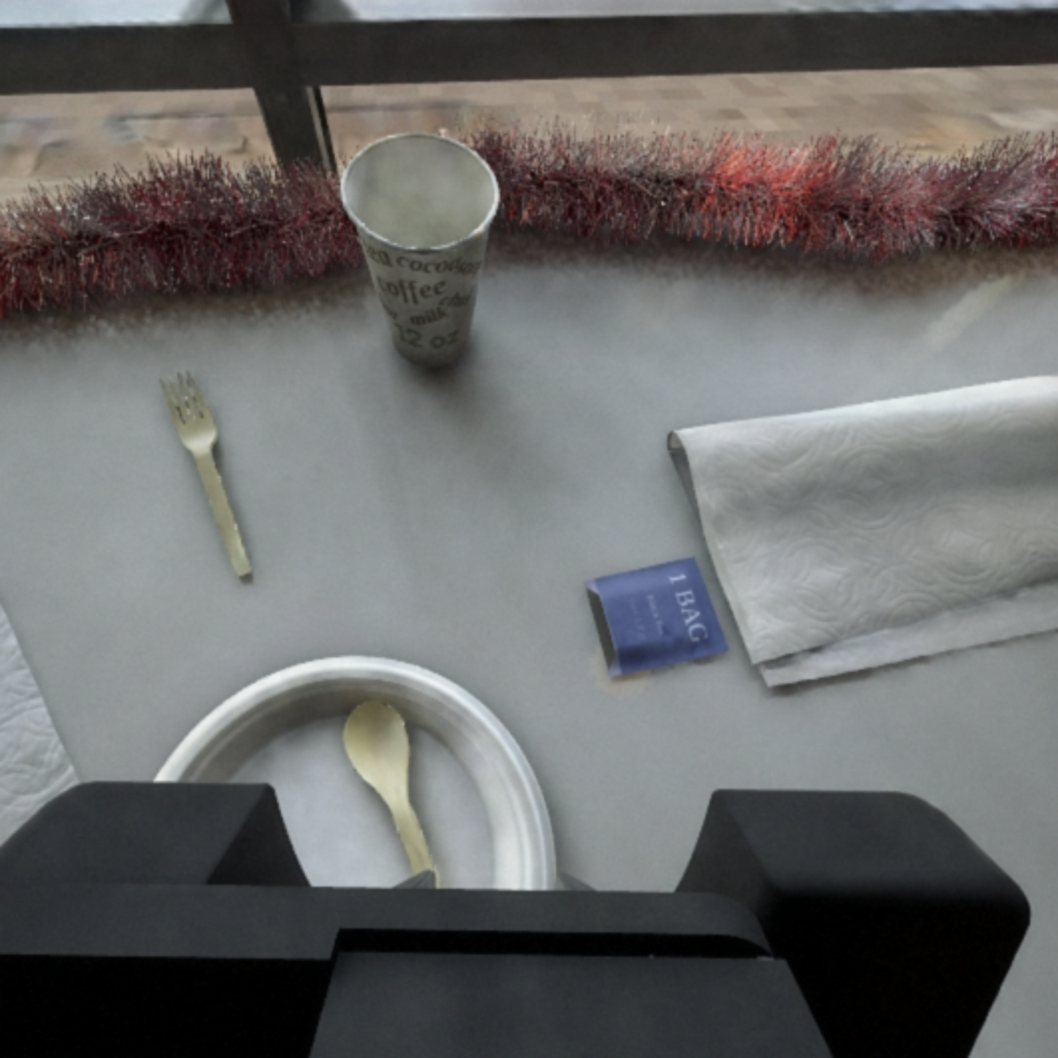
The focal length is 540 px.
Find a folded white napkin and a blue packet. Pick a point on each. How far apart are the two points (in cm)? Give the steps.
Folded white napkin: at (831, 538), depth ≈ 36.8 cm
Blue packet: at (674, 612), depth ≈ 34.9 cm
Difference across the image ≈ 12.3 cm
Depth difference = 36.8 - 34.9 = 1.9 cm
Total distance = √(difference across the image² + depth difference²) = √(12.3² + 1.9²) = 12.4 cm
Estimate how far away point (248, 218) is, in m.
0.394
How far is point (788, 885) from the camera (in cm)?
4.0
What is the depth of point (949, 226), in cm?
43.8
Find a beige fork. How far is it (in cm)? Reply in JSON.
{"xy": [196, 439], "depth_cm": 36.9}
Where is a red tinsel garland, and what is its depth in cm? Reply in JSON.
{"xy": [805, 186], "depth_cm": 43.0}
